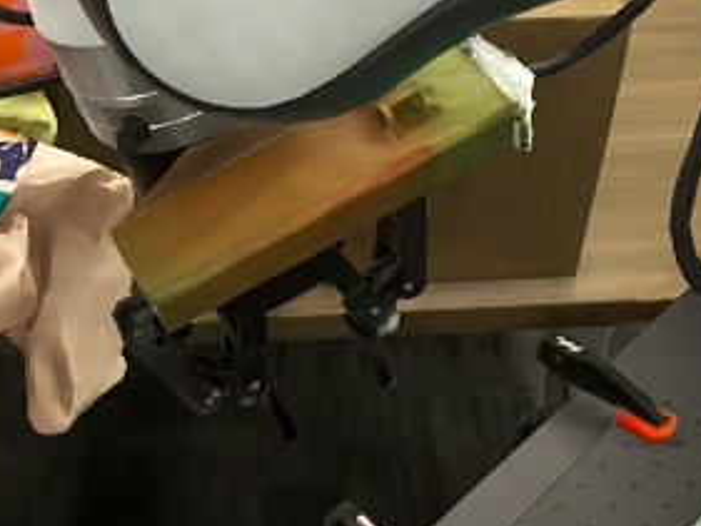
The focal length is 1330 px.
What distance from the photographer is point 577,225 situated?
1.109 meters

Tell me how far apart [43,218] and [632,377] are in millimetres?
512

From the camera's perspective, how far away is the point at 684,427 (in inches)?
38.00

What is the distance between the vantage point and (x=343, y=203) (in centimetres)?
43.0

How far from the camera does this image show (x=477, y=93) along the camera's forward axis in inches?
17.40

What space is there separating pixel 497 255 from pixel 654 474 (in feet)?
0.842

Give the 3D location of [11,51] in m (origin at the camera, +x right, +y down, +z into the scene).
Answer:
(-0.187, -0.118, 0.726)

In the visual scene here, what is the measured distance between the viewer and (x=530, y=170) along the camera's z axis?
3.489 ft

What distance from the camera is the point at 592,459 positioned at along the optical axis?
3.086ft

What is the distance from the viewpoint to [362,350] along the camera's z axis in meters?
0.600

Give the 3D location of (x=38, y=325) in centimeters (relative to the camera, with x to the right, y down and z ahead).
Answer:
(-16.4, 3.3, 68.9)

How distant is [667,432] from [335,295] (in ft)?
0.993

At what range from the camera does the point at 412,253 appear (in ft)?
1.869

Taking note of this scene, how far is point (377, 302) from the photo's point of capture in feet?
1.869

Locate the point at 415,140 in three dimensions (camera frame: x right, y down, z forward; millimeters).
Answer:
(20, -39, 436)
